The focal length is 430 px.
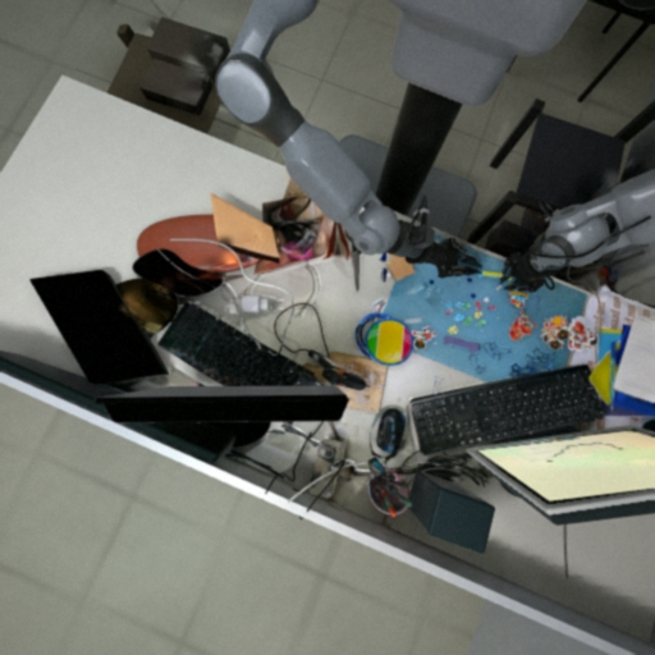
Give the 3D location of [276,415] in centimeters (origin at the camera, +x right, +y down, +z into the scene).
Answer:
(-7.5, 12.9, 63.6)

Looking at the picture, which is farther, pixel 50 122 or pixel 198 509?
pixel 198 509

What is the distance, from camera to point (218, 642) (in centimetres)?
155.6

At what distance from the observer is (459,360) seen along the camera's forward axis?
102.1 centimetres

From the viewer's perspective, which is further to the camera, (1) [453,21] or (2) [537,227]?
(2) [537,227]

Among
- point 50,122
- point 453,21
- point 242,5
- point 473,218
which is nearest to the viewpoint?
point 453,21

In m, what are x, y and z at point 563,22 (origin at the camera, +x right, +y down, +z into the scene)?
(0.339, -0.438, 0.618)

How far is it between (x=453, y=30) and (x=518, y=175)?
55.65 inches

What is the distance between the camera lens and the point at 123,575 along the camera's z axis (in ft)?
5.203

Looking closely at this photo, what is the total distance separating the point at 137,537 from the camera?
5.282 feet

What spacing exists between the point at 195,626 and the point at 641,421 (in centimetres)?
159.2

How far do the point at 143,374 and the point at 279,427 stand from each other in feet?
1.058

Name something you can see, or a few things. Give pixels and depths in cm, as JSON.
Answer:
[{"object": "teal cutting mat", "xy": [430, 305], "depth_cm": 104.3}, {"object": "screen", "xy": [530, 470], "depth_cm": 74.7}, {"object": "white printed sheet", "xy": [618, 315], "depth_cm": 105.2}, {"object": "tan card", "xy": [253, 242], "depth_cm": 96.7}, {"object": "black keyboard", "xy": [549, 398], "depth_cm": 98.8}]

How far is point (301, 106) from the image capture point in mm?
1956

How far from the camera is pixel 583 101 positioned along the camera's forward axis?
2.010 m

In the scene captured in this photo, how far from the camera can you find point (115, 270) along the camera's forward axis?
40.73 inches

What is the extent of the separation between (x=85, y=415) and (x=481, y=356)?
0.860 m

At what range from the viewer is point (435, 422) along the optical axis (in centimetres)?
97.5
